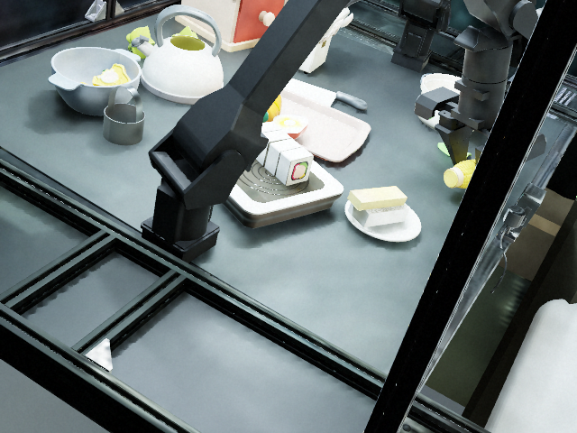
Q: How far away from the viewer does the white sushi slice at (279, 147) sit in millimetres? Leave out the unit.
A: 921
Q: Relative to the camera, is the toy food block at (385, 216) farther off than the toy kettle at (169, 79)? Write 1 for yes and 0 for no.
A: 0
Q: Is the spot at pixel (533, 81) nearer to the point the photo was taken from than the spot at pixel (194, 420)? Write 1 for yes and 0 for no.
A: 1
Q: At what distance from the camera does the spot at pixel (417, 235) appear in millimetres? Leave out the unit.
A: 962
Q: Estimate the distance that separates the white sushi slice at (279, 147) and the toy food block at (385, 216). [millimetres] Leave out the unit.
A: 158
Q: Where along the depth axis is the spot at pixel (315, 210), counting from the camera in millimetres? Leave out the unit.
A: 939
